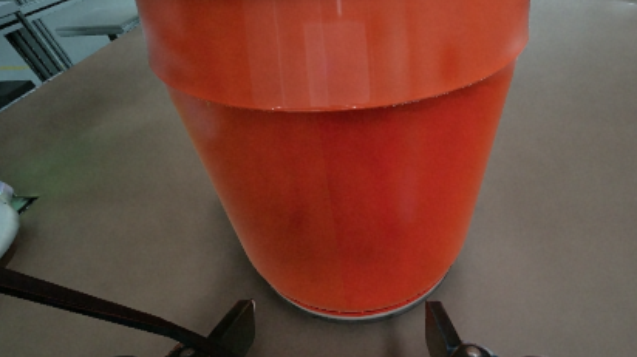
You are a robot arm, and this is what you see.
the move, not forward, that aims the claw at the spot at pixel column 622, row 336? In centimeters, please. Roughly is fine. Answer in a sentence. Answer: The gripper is lined up with the spot at pixel column 622, row 336 once it moves 19 cm to the right and 4 cm down.
the move, not forward, that aims the claw at the spot at pixel column 113, row 181? In centimeters, please. Roughly is fine. Answer in a sentence. Answer: The gripper is lined up with the spot at pixel column 113, row 181 once it moves 27 cm to the left and 5 cm up.
After a 2 cm push forward along its pointing axis, is the end effector still shy of the spot at pixel column 622, row 336? (yes/no) Answer: yes
How much approach distance remains between the fingertips and the spot at pixel column 113, row 181? In centimeters, please. Roughly is fine. Answer in a sentence. Answer: For the fingertips to be even with the spot at pixel column 113, row 181, the arm must advance 17 cm.
